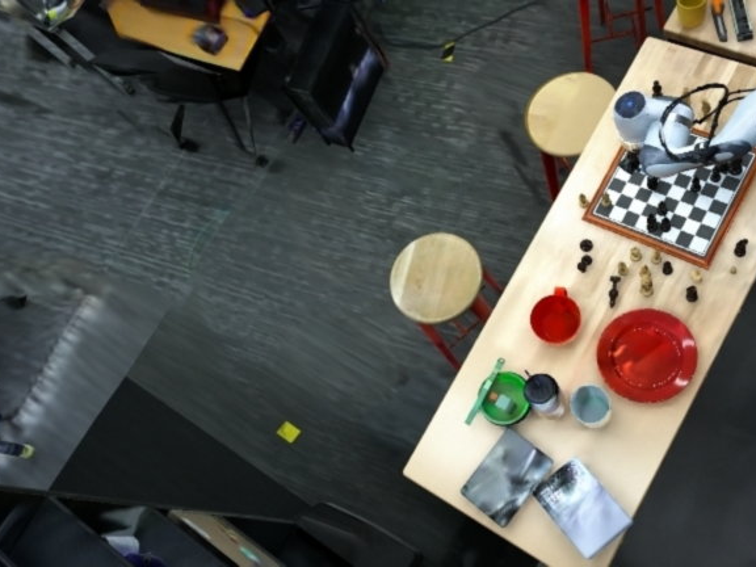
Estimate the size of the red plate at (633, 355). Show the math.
True size ≈ 25.9 cm
Opposite edges: (596, 355), (698, 355)
Size in the image = 698 - 596 = 102 px
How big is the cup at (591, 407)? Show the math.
True size ≈ 11.1 cm
Opposite edges: (591, 384), (591, 427)
Size in the image = 427 - 384 = 43 px
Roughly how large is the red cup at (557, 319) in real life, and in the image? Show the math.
True size ≈ 14.4 cm
Opposite edges: (540, 299), (573, 338)
Size in the image = √((573 - 540)² + (338 - 299)²) = 51 px
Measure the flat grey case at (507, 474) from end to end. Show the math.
True size ≈ 22.0 cm
Opposite edges: (481, 510), (532, 443)
Size in the image = √((532 - 481)² + (510 - 443)²) = 84 px
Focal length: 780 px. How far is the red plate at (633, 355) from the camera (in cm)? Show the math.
Depth = focal length · true size / size in the image = 780 · 25.9 / 102 = 198.1 cm
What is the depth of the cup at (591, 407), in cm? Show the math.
Depth = focal length · true size / size in the image = 780 · 11.1 / 43 = 201.3 cm
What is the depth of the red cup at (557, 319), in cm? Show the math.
Depth = focal length · true size / size in the image = 780 · 14.4 / 51 = 220.2 cm
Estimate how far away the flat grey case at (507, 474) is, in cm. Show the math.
Depth = focal length · true size / size in the image = 780 · 22.0 / 84 = 204.3 cm
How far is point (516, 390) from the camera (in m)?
2.155
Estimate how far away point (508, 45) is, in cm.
374.4
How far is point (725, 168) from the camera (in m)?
2.168
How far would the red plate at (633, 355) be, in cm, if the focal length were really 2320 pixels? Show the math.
Depth = focal length · true size / size in the image = 2320 · 25.9 / 102 = 589.1 cm
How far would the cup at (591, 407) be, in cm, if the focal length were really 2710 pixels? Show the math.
Depth = focal length · true size / size in the image = 2710 · 11.1 / 43 = 699.6 cm
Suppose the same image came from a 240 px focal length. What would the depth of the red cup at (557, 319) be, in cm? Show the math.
Depth = focal length · true size / size in the image = 240 · 14.4 / 51 = 67.8 cm
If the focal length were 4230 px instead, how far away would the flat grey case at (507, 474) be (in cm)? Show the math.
Depth = focal length · true size / size in the image = 4230 · 22.0 / 84 = 1107.9 cm
